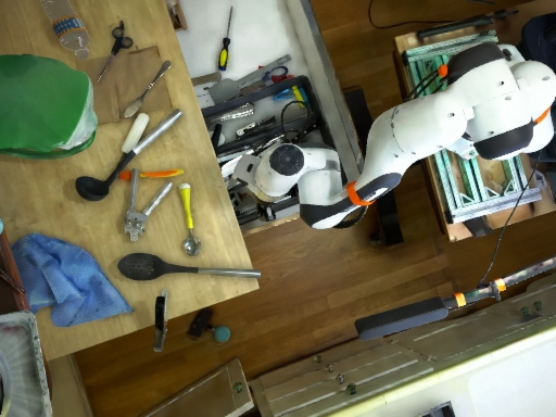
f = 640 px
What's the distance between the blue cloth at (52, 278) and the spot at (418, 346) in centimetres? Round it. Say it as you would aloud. one hundred nineteen centimetres
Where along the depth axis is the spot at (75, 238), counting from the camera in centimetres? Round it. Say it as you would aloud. one hundred sixty centimetres
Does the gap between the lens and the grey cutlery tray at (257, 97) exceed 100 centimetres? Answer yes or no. yes
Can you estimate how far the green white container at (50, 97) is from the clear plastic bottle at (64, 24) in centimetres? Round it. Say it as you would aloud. twenty-seven centimetres
